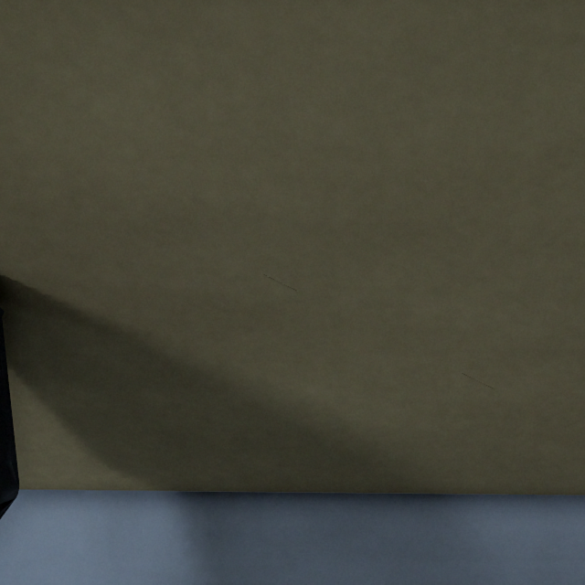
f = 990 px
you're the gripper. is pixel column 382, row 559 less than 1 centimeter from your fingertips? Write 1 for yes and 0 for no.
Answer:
0
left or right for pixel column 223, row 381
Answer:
Pixel column 223, row 381? left.
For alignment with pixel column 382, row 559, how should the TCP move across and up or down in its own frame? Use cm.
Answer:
It's 0.1 centimeters left and 2.8 centimeters down in the gripper's frame.
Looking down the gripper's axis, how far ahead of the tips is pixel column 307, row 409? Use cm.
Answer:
1.1 centimeters forward.
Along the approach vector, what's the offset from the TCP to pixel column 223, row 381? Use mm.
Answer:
Approximately 9 millimeters.
